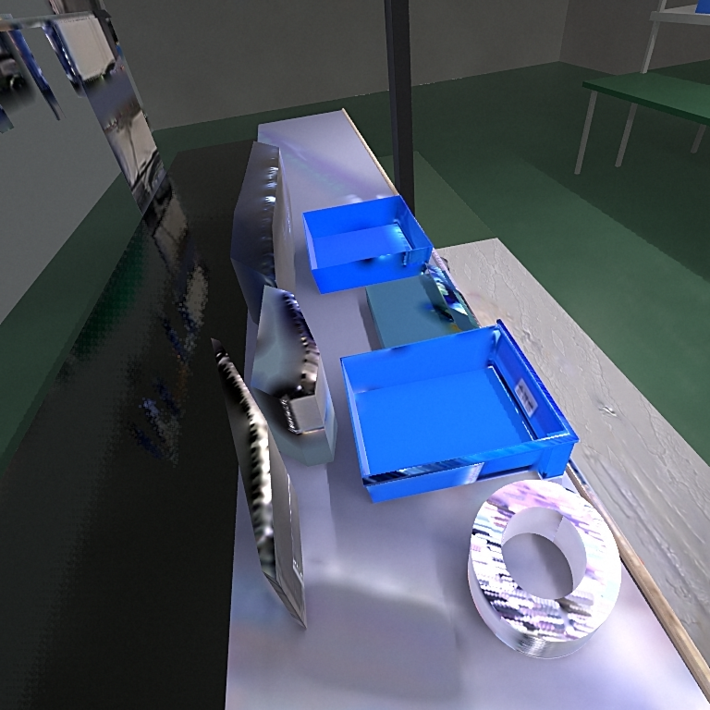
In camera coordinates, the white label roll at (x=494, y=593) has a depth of 0.390 meters.
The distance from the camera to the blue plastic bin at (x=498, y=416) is 0.606 meters.
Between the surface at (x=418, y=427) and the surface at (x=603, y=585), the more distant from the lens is the surface at (x=418, y=427).
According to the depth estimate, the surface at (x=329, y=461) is 0.585 meters from the camera.
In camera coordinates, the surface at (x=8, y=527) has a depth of 1.038 meters.
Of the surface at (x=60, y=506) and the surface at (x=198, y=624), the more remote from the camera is the surface at (x=60, y=506).
